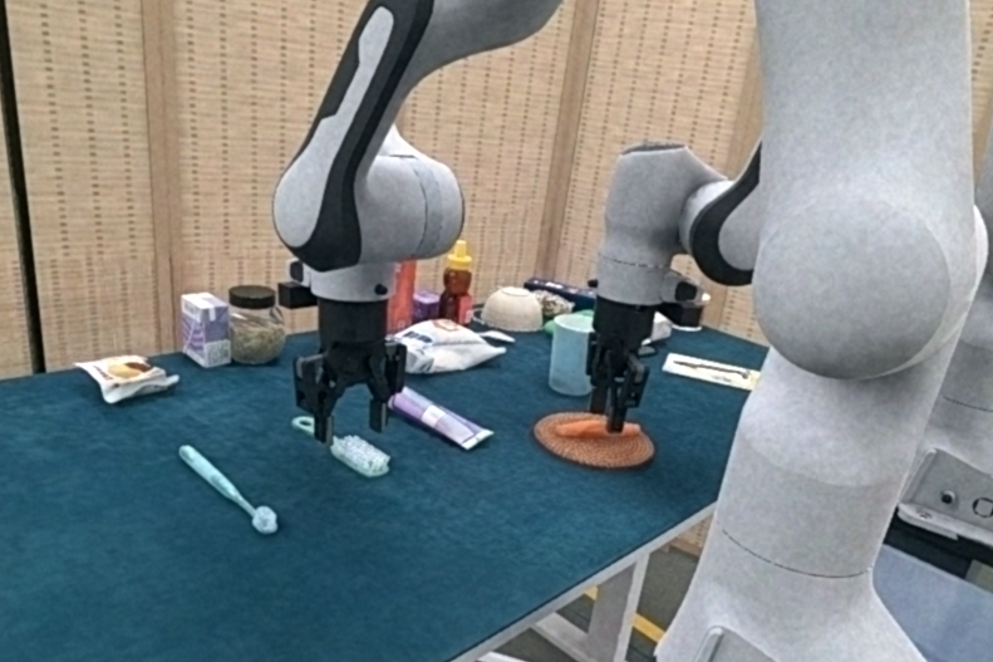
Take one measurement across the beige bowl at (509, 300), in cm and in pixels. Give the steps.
Actual size ≈ 10.3 cm
Edges: (485, 303), (540, 311)
Apparent size = √((540 − 485)² + (311 − 303)²) = 56 px
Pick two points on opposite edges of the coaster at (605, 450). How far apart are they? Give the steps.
Actual size ≈ 15.5 cm
Edges: (534, 431), (654, 451)
Apparent size = √((654 − 534)² + (451 − 431)²) = 122 px
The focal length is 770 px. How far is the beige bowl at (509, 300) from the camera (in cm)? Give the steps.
Distance = focal length × actual size ÷ apparent size = 770 × 10.3 ÷ 56 = 141.6 cm
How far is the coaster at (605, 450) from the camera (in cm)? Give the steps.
Distance = focal length × actual size ÷ apparent size = 770 × 15.5 ÷ 122 = 97.8 cm
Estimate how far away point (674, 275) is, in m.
0.90
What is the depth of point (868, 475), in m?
0.47
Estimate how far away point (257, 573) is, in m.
0.67
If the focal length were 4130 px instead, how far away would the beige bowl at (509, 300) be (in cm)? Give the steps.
Distance = focal length × actual size ÷ apparent size = 4130 × 10.3 ÷ 56 = 759.6 cm
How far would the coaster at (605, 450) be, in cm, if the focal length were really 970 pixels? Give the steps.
Distance = focal length × actual size ÷ apparent size = 970 × 15.5 ÷ 122 = 123.2 cm
